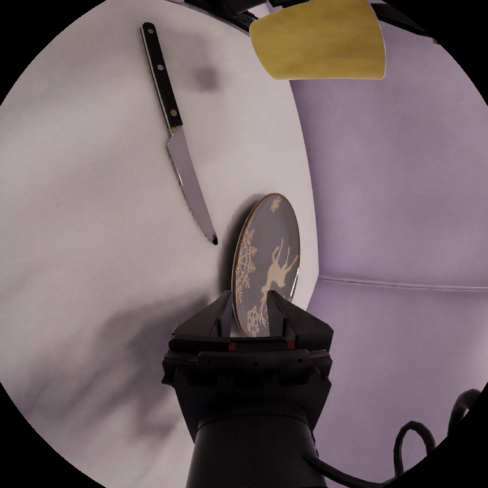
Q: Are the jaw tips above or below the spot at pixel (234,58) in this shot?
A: Below.
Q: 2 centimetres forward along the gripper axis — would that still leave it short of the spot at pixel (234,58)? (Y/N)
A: Y.
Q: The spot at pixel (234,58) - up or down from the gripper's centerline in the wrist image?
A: Up.
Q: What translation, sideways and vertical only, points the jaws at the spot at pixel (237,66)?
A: Left: 1.4 centimetres, then up: 29.7 centimetres.
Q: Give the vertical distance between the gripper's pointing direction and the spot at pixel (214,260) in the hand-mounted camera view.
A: Up: 3.6 centimetres.
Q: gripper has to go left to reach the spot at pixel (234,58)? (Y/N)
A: Y.
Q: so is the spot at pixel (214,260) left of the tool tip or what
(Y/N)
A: Y.
